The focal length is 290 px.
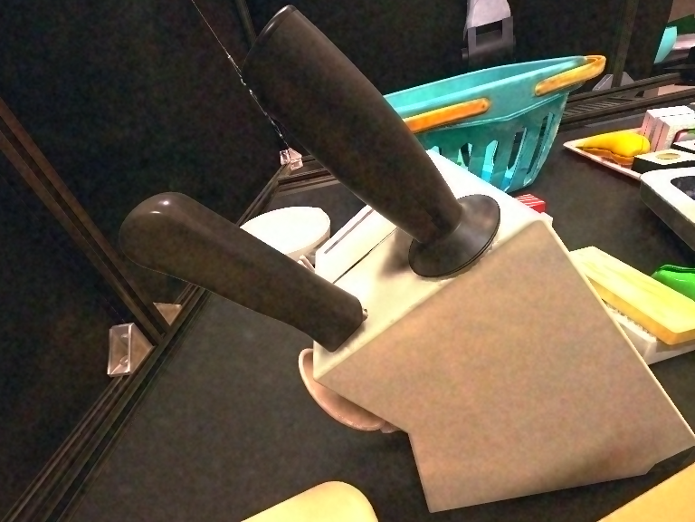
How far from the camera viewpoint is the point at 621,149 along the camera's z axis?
34.4 centimetres

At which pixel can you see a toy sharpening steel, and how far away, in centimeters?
[276, 72], 4.5 centimeters

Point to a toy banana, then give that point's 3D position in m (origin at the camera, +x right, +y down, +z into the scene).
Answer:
[623,145], at (0.321, -0.134, 0.341)

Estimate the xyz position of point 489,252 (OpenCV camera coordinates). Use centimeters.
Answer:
(3.0, -0.2, 6.1)

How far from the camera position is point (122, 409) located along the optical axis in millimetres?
196

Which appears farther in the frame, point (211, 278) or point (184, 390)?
point (184, 390)

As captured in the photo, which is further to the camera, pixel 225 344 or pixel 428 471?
pixel 225 344

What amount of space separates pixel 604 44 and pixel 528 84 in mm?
630

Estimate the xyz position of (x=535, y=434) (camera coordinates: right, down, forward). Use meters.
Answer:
(0.063, 0.058, 0.099)

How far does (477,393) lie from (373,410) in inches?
1.20

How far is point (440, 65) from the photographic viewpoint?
2.288ft

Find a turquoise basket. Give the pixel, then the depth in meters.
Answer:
(448, 110), 0.253 meters

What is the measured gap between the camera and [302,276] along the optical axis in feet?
0.22

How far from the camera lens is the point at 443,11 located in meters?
0.65

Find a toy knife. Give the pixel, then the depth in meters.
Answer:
(217, 253), 0.058 meters

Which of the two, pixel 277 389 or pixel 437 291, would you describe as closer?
pixel 437 291

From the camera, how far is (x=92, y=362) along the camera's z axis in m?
0.21

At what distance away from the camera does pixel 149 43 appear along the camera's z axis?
323 mm

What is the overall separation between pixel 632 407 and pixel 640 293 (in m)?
0.10

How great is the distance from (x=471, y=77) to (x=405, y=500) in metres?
0.49

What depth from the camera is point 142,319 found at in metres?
0.22
